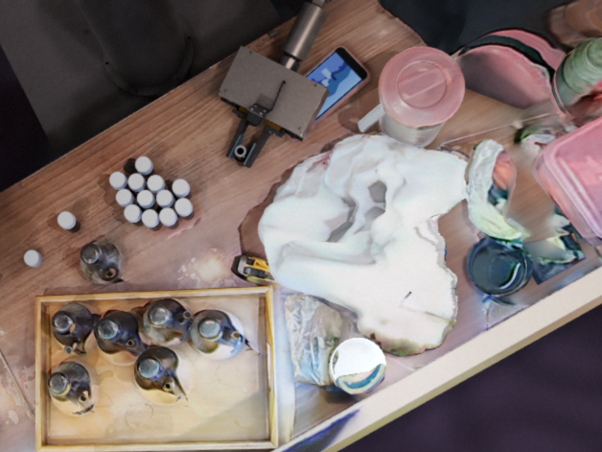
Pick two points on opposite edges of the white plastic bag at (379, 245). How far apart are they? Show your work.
True size ≈ 28.0 cm
Edge pixels: (260, 239), (444, 249)
Size in the image = √((444 - 260)² + (249 - 239)²) = 184 px
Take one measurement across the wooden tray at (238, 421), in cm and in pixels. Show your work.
True size ≈ 38.2 cm
Edge pixels: (35, 372), (275, 367)
Size in the image = √((275 - 35)² + (372 - 367)²) = 240 px
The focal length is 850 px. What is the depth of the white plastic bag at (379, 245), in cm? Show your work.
Distance = focal length · true size / size in the image = 850 · 28.0 / 184 = 129.3 cm
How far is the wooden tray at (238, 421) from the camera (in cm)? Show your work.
Distance = focal length · true size / size in the image = 850 · 38.2 / 240 = 135.3 cm
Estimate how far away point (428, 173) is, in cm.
130.2
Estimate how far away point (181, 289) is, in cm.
134.4
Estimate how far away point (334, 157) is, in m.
1.300
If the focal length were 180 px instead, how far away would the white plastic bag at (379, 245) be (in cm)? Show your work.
Distance = focal length · true size / size in the image = 180 · 28.0 / 184 = 27.4 cm
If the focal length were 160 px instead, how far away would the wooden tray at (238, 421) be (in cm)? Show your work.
Distance = focal length · true size / size in the image = 160 · 38.2 / 240 = 25.5 cm
